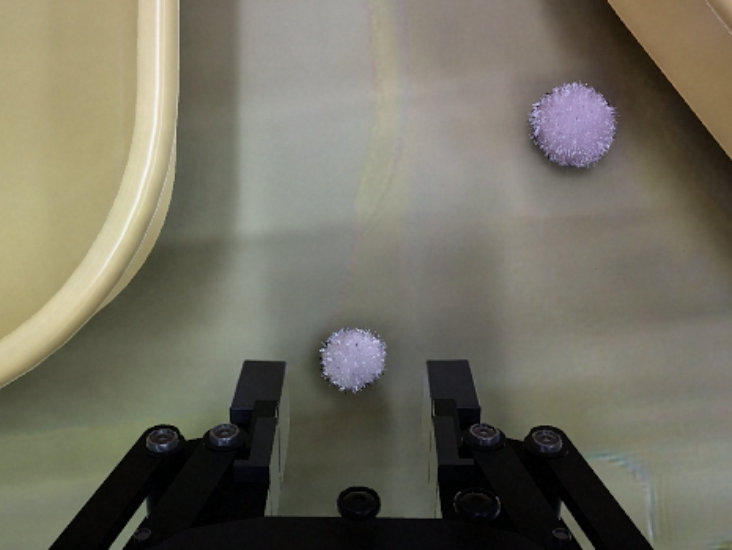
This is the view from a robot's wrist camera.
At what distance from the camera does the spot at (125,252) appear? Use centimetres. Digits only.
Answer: 13.8
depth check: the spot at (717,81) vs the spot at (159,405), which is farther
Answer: spot at (159,405)
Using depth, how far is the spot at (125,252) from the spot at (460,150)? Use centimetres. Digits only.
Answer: 9.3
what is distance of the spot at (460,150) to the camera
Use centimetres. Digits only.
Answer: 20.7
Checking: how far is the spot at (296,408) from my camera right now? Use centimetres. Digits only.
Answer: 20.3
